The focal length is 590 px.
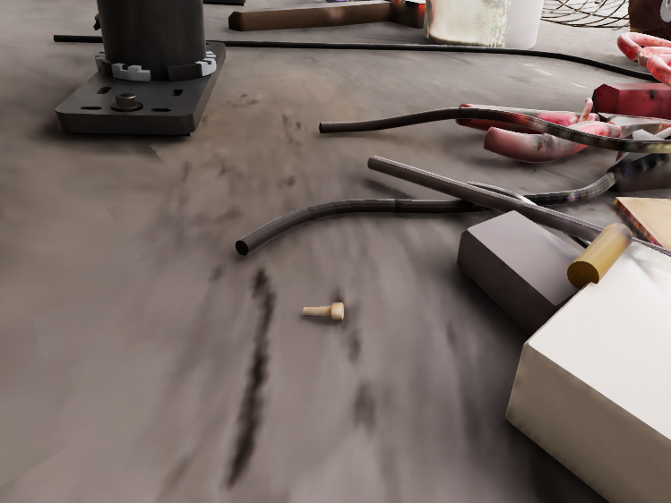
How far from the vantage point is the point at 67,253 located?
0.21 meters

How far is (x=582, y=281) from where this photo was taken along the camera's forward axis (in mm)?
163

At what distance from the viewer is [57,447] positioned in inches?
5.40

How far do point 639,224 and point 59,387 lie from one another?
0.739 feet

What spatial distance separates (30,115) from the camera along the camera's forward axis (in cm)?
33.9

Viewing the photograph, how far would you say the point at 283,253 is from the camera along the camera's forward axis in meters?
0.22

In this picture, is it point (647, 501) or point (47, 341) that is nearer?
point (647, 501)

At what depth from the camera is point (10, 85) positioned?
39.0 cm

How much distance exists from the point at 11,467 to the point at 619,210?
0.817 ft

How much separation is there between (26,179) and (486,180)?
21.2 centimetres

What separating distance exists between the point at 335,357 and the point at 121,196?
13.6cm

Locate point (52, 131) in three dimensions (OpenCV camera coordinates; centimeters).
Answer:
(-15.0, -6.4, 31.9)

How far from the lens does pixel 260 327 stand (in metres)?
0.18

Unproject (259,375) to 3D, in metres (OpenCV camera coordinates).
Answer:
(-0.020, 0.034, 0.160)

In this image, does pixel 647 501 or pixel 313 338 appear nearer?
pixel 647 501

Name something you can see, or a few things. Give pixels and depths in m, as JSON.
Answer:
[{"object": "hammer", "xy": [364, 2], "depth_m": 0.683}, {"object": "black cable", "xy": [537, 123], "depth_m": 0.305}, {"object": "grey cable", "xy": [491, 197], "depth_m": 0.239}]

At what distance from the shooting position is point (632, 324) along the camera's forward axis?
0.14m

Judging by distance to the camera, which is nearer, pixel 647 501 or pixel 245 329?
pixel 647 501
